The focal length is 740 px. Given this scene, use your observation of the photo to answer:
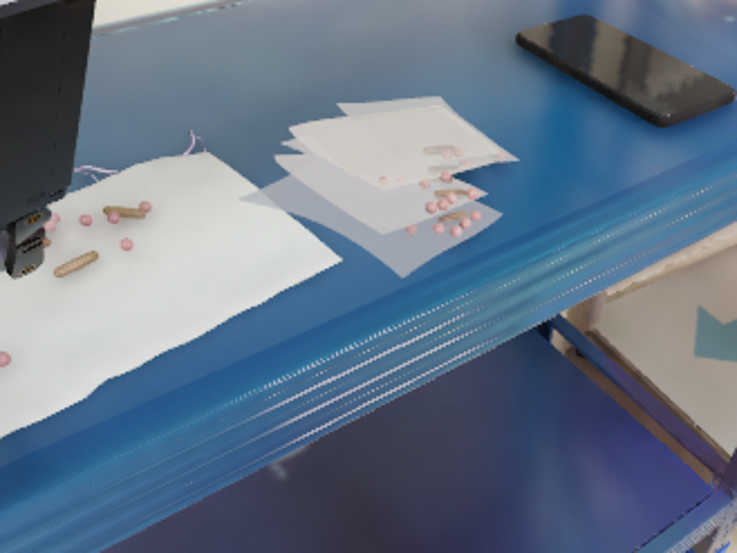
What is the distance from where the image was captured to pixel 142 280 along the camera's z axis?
366mm

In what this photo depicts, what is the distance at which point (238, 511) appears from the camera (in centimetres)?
90.6

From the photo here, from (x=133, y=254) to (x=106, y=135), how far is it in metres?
0.125

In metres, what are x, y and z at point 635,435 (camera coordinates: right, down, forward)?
(0.352, 0.208, 0.932)

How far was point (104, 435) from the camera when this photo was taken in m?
0.301

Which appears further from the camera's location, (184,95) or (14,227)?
(184,95)

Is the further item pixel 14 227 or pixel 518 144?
pixel 518 144

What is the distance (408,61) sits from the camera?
0.532 meters

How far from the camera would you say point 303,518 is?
890 mm

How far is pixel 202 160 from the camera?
1.458ft

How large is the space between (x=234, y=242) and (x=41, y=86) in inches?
9.02

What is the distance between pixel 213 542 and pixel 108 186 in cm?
57.3

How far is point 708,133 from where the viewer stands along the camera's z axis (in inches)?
17.31

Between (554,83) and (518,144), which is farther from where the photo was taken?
(554,83)

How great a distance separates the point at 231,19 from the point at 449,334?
1.185 feet

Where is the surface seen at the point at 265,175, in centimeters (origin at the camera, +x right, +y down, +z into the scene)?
(-5.5, -5.7, 43.2)

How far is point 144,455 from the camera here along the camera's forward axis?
0.982 ft
